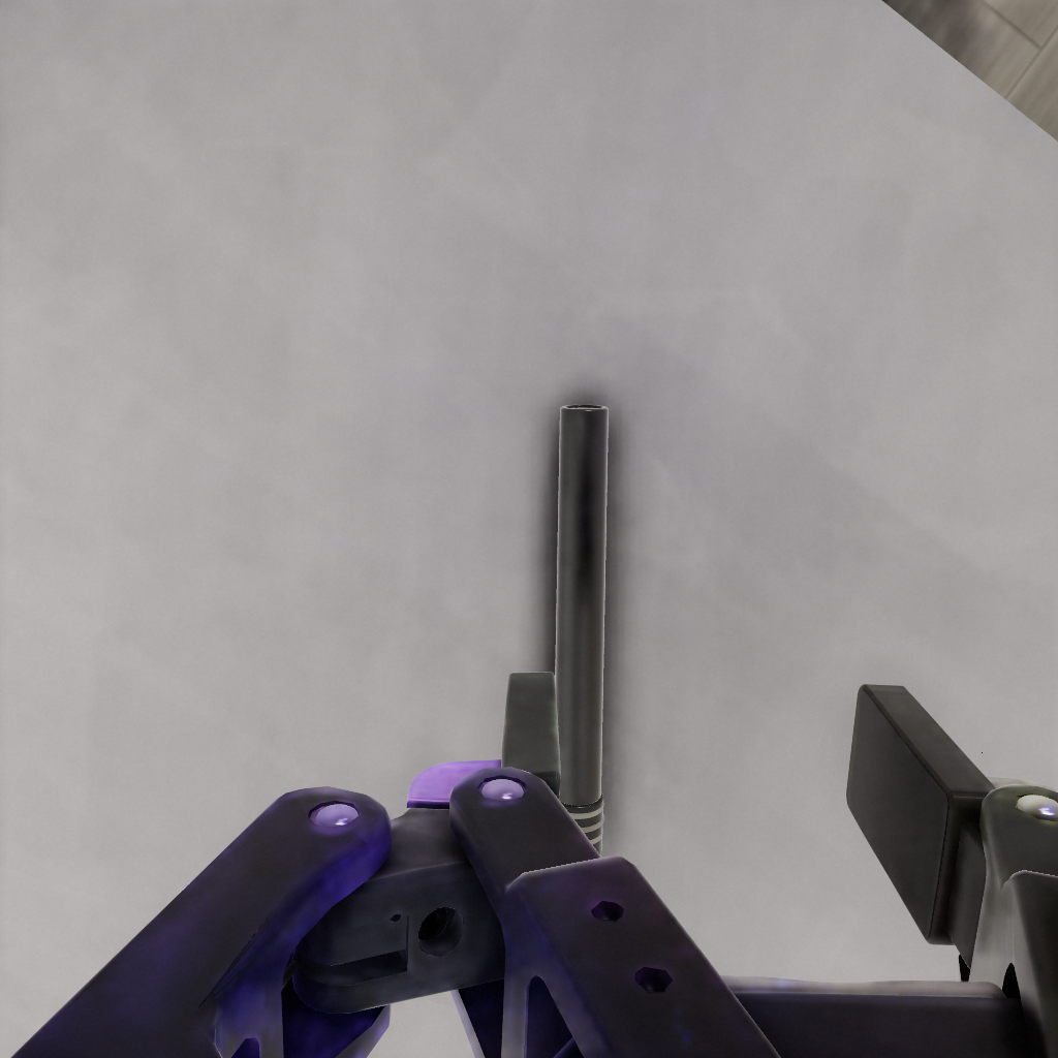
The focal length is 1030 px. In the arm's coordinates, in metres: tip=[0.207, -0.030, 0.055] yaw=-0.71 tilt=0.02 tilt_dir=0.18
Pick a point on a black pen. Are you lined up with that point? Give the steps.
Black pen: pixel (573, 722)
Spot straight below the gripper: (652, 620)
Error right in the picture ≈ -0.016 m
Error up in the picture ≈ -0.019 m
Picture right, in the arm's axes = (cos(yaw), sin(yaw)) = (cos(-0.71), sin(-0.71)) = (0.758, -0.652)
Picture up, in the arm's axes = (-sin(yaw), cos(yaw)) = (0.652, 0.758)
Move = error right * picture right + error up * picture up = -0.016 * (0.758, -0.652) + (-0.019) * (0.652, 0.758) = (-0.025, -0.004) m
New position = tip + move = (0.207, -0.030) + (-0.025, -0.004) = (0.182, -0.034) m
Distance to move = sqrt((-0.025)^2 + (-0.004)^2) = 0.025 m
Lined up (within 0.02 m)? 0.025 >= 0.02, so no
